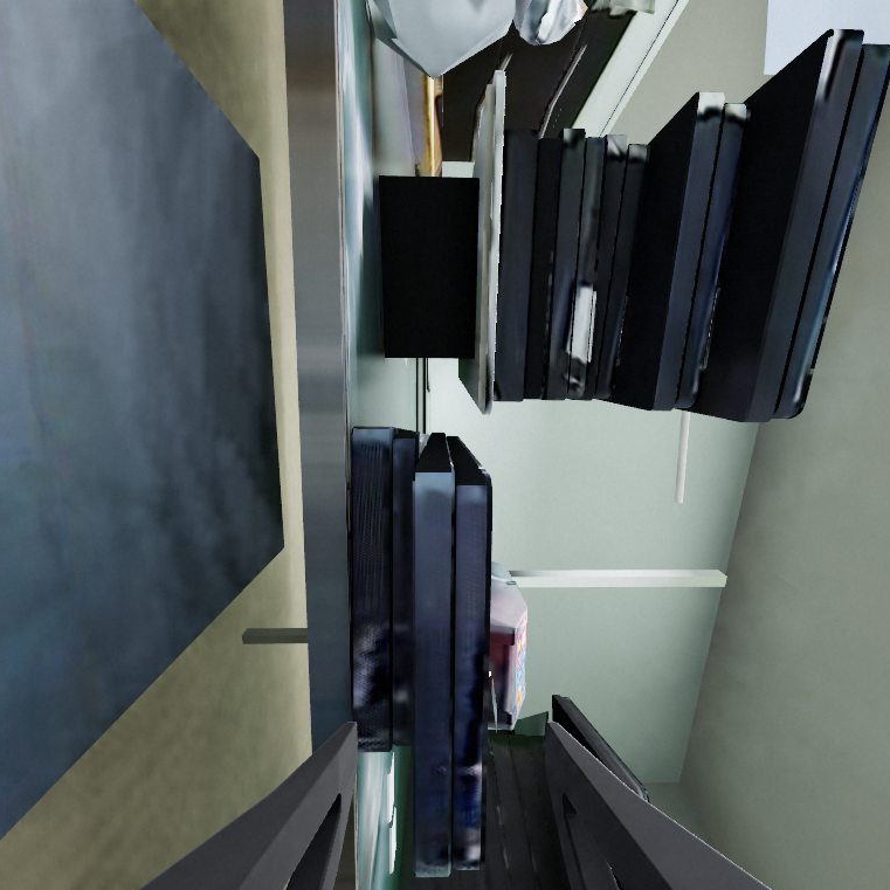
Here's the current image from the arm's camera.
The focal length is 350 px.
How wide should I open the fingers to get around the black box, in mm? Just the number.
66

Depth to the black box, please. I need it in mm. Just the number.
237

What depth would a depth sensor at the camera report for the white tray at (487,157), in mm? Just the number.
200

